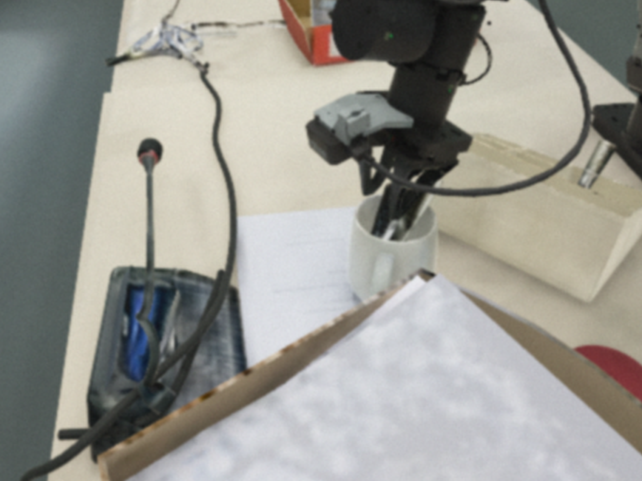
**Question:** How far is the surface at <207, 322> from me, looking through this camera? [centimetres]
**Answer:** ~59.7 centimetres

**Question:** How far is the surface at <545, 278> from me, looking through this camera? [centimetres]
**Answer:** ~69.6 centimetres

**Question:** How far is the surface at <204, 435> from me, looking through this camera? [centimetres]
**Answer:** ~34.5 centimetres

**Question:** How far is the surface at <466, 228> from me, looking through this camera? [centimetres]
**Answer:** ~73.6 centimetres

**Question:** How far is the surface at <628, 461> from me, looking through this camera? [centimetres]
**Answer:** ~28.9 centimetres

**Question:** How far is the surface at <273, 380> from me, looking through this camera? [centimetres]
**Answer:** ~36.4 centimetres

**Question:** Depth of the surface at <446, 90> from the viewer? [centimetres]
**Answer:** ~53.3 centimetres

